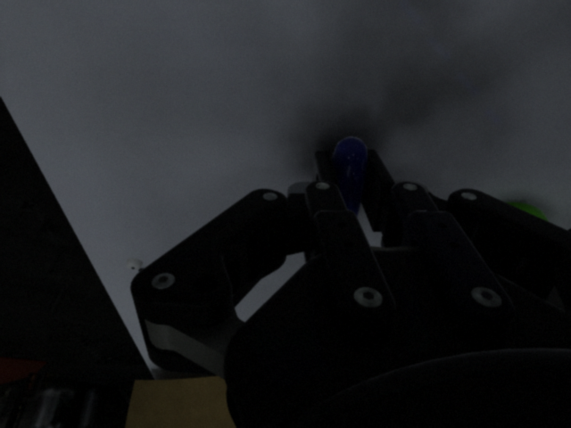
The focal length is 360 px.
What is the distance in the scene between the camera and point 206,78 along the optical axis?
138 mm

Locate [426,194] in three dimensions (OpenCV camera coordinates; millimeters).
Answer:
(47, -6, 122)

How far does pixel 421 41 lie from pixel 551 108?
0.069m

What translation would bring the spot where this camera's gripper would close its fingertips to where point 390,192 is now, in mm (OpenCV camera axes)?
(12, 13, -36)

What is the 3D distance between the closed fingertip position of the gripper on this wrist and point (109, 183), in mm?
116

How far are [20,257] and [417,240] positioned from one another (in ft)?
5.742

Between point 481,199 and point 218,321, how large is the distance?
9.3 centimetres

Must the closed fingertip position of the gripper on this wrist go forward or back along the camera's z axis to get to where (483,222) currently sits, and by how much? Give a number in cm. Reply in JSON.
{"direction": "back", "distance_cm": 5.5}

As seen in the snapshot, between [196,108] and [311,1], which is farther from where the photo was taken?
[196,108]

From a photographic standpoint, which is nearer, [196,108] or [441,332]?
[441,332]

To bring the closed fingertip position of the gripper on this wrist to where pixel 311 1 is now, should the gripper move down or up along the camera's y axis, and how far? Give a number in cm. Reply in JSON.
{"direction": "up", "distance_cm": 4.7}

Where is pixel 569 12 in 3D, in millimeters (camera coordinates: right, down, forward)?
(95, -67, 121)

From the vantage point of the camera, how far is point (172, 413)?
1.332 ft

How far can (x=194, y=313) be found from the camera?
81 millimetres

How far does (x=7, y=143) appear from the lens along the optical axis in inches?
39.03

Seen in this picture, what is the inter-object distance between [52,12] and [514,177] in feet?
0.685

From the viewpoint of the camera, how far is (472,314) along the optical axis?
0.241 feet

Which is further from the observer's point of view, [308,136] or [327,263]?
[308,136]

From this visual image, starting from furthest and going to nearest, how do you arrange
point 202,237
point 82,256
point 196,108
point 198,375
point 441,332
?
point 82,256, point 198,375, point 196,108, point 202,237, point 441,332

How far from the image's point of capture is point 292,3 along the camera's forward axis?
4.61 inches

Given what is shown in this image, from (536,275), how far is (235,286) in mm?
96

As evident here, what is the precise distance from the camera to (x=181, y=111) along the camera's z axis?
0.490 feet

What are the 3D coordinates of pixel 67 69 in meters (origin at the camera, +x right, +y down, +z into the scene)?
(-0.080, -0.053, 0.134)

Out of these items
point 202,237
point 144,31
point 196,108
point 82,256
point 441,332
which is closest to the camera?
point 441,332

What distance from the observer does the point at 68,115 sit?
0.150m

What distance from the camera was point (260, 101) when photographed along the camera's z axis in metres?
0.146
